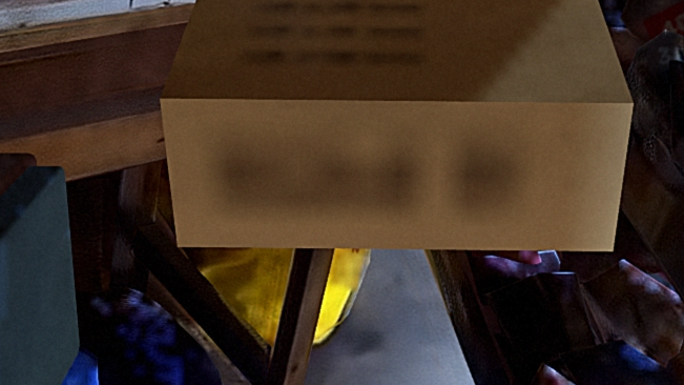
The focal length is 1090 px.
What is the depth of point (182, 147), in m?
0.127
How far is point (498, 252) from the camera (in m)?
1.185
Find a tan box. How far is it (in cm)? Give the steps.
Pixel: (475, 44)
Edge pixels: (177, 50), (616, 55)
Apparent size = √((616 - 177)² + (55 - 50)²) = 439 px
Real size ≈ 5.4 cm
Depth = focal length · real size / apparent size = 1090 · 5.4 / 439 = 13.4 cm
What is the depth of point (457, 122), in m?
0.125
